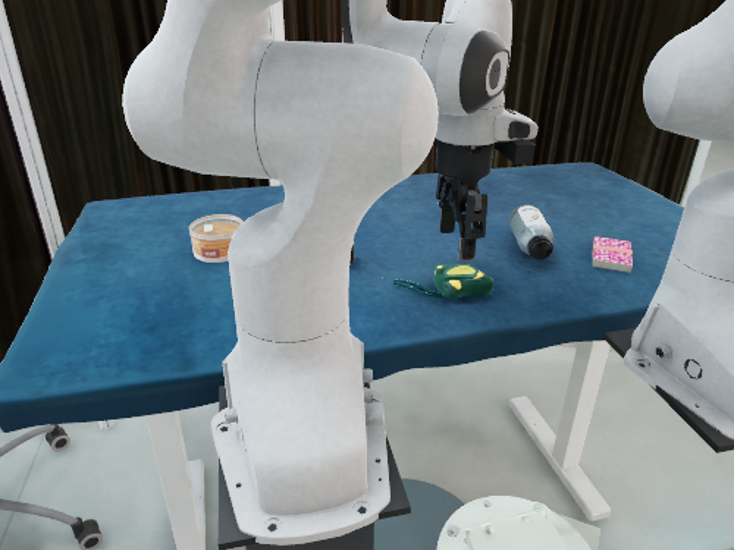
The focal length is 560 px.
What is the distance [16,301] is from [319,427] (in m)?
1.17

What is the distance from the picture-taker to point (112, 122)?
4.045ft

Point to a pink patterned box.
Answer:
[620, 253]

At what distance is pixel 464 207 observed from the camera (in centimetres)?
75.6

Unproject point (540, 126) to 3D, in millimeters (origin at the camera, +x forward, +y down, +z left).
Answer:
(1513, -405, -474)

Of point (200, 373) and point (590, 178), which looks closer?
point (200, 373)

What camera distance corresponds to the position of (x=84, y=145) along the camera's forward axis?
48.88 inches

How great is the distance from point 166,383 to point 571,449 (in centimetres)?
110.5

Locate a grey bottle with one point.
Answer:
[526, 223]

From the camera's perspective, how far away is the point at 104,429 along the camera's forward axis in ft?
5.23

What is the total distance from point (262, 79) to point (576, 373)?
115.3 centimetres

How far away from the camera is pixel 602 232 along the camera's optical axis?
1035 millimetres

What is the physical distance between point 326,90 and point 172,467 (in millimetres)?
942

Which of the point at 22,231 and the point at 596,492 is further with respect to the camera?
the point at 596,492

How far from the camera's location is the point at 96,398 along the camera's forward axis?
0.67 meters

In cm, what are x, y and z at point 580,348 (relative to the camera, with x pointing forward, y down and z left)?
(130.1, 16.9, -49.4)

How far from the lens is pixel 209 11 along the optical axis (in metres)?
0.36

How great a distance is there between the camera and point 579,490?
1399 mm

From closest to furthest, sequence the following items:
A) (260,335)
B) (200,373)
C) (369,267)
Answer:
(260,335)
(200,373)
(369,267)
